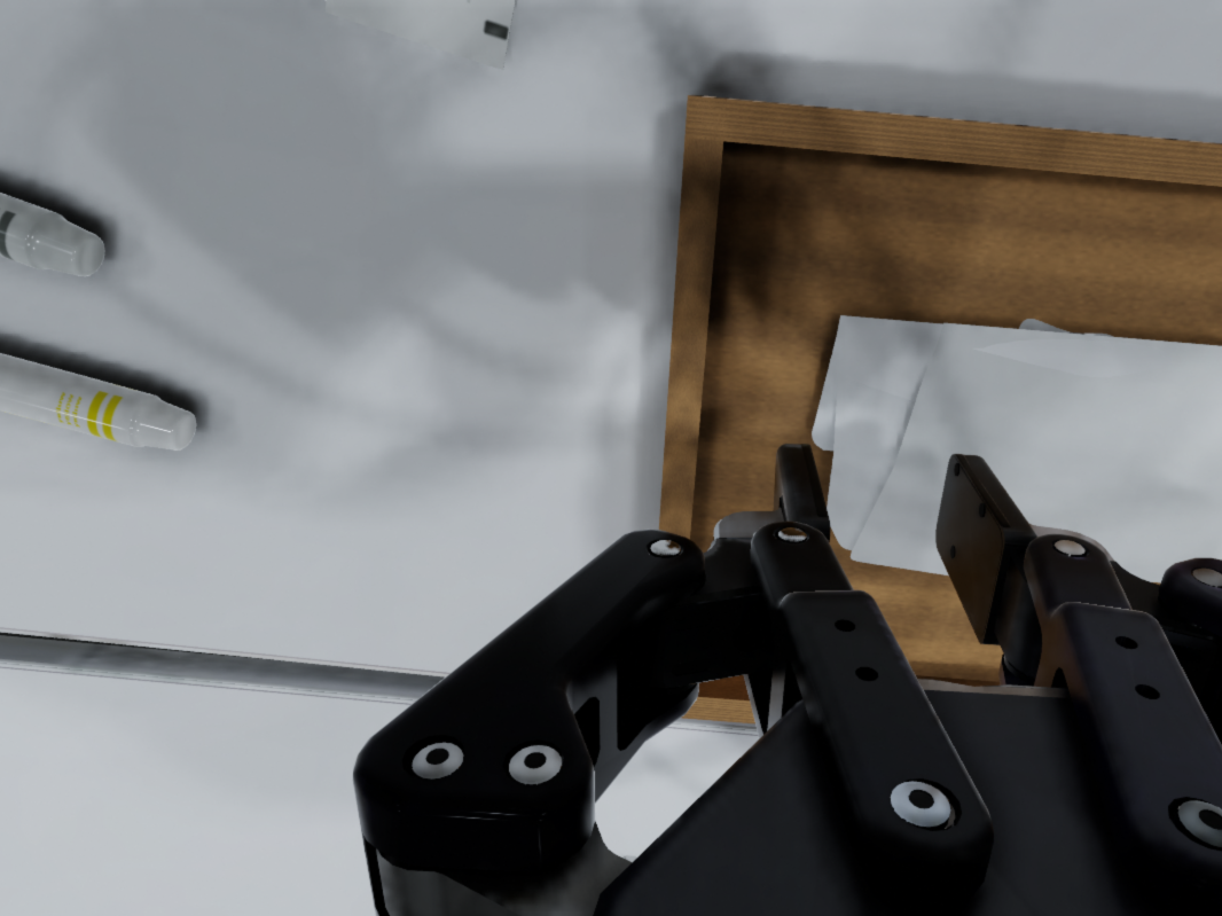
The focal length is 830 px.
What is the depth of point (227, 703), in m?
0.265
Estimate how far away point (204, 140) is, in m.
0.195
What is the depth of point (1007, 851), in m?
0.077
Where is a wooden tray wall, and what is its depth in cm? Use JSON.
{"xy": [702, 198], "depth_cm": 17.5}
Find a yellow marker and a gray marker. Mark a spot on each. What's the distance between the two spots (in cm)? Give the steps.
Yellow marker: at (6, 385), depth ≈ 20.7 cm
Gray marker: at (62, 249), depth ≈ 19.4 cm
Offset in the image plane ≈ 3.9 cm
Depth offset = 20.7 - 19.4 = 1.3 cm
Straight-line distance = √(offset in the image plane² + depth offset²) = √(3.9² + 1.3²) = 4.1 cm
